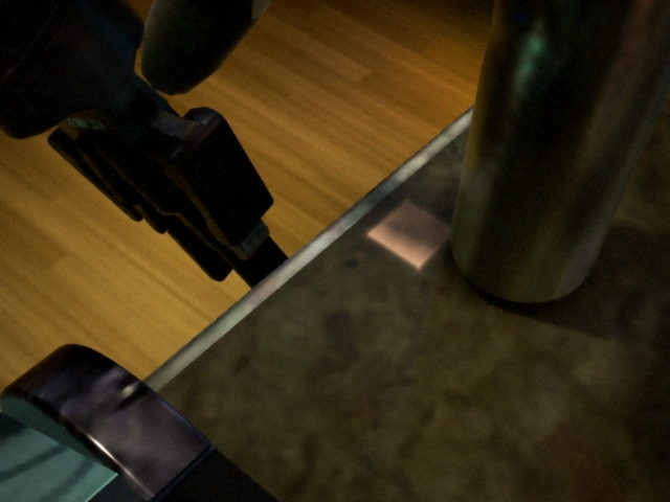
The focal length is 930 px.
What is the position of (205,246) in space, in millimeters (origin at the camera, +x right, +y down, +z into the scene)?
(-64, -2, 460)

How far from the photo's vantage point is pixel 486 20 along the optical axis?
6.748 feet

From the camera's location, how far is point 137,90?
1.203 ft

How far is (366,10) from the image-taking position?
205.4 centimetres

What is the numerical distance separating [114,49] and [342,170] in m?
1.355

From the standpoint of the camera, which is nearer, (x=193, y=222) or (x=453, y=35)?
(x=193, y=222)

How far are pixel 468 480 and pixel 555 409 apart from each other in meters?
0.042

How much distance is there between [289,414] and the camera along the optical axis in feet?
1.002

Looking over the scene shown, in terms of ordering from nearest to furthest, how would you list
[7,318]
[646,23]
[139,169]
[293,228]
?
1. [646,23]
2. [139,169]
3. [7,318]
4. [293,228]

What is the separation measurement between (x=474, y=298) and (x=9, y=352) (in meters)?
1.200

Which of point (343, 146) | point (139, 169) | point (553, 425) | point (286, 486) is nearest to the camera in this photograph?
point (286, 486)

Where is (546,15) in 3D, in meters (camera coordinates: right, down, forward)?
(0.058, -0.065, 0.254)

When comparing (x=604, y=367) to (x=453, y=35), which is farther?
(x=453, y=35)

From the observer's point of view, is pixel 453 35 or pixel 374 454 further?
pixel 453 35

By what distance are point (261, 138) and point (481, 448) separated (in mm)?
1493

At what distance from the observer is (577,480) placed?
0.295m

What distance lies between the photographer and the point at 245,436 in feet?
0.981

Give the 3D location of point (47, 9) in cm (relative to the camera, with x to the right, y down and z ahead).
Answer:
(-10.6, -8.9, 34.1)

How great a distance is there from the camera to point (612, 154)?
282mm

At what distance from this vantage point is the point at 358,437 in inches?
11.85

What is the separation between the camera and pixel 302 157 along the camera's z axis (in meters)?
1.727

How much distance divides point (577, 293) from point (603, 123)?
0.094 metres

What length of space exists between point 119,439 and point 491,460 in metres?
0.118
